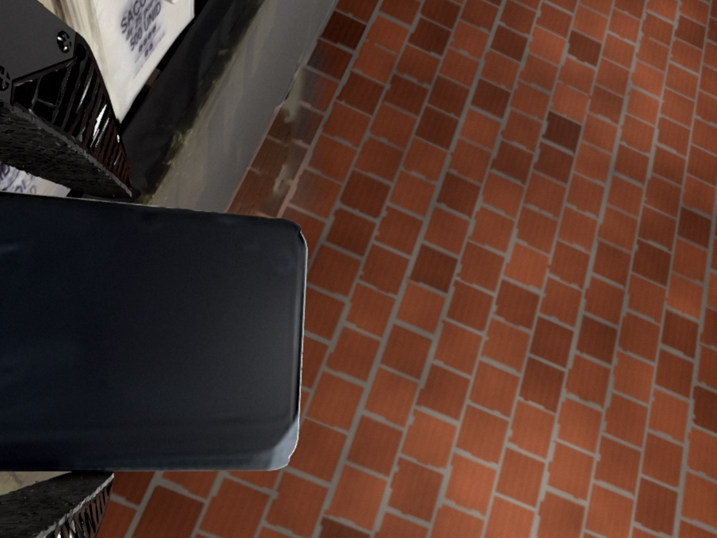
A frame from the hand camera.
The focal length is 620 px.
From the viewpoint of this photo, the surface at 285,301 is 20 cm away.
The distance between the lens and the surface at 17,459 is 17 cm.
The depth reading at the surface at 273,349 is 20 cm.
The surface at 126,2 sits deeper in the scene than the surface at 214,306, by 65 cm.
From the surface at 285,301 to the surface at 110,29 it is 77 cm.
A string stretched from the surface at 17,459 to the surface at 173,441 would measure 4 cm.
